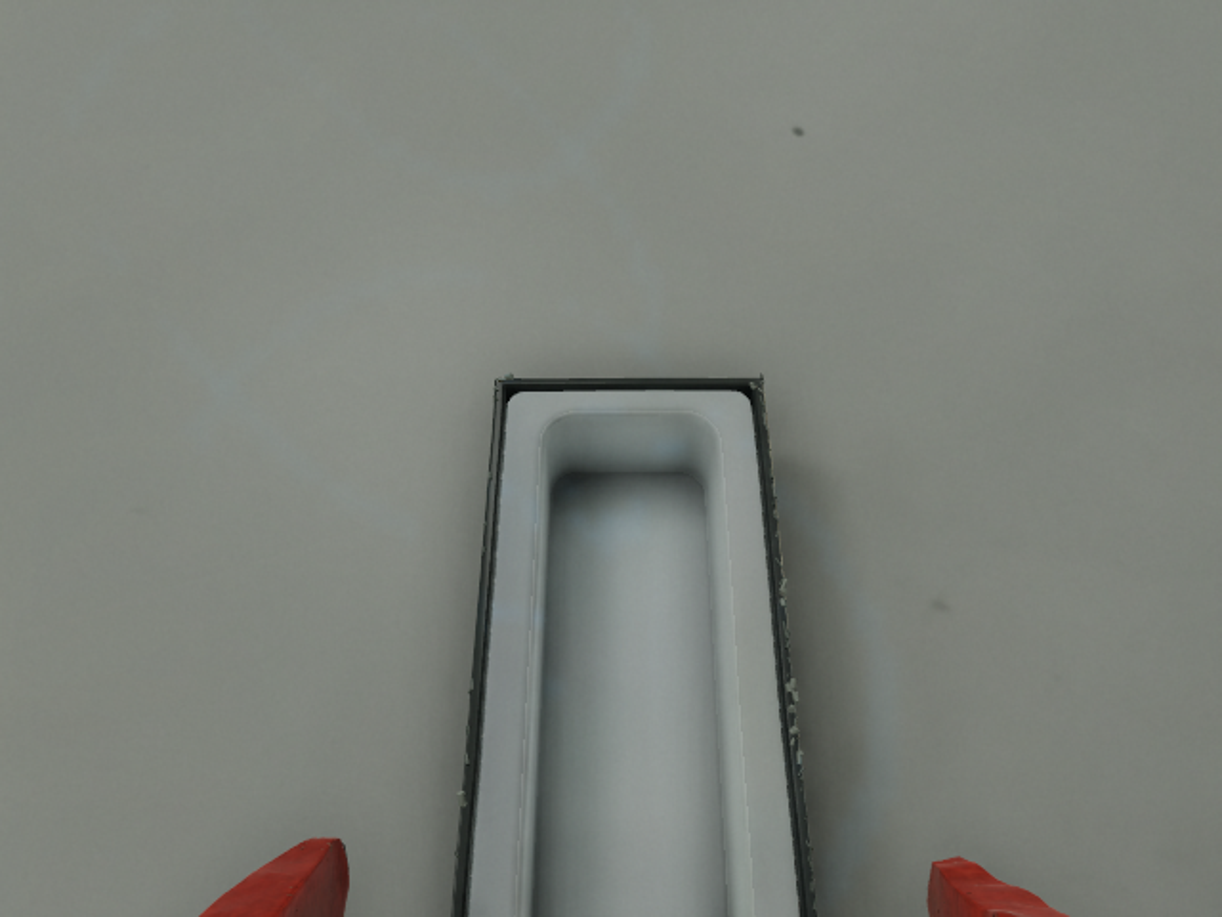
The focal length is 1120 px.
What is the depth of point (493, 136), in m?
0.264
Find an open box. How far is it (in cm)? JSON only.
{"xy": [598, 589], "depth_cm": 19.2}
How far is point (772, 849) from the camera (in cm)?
14.9
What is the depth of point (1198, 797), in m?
0.177
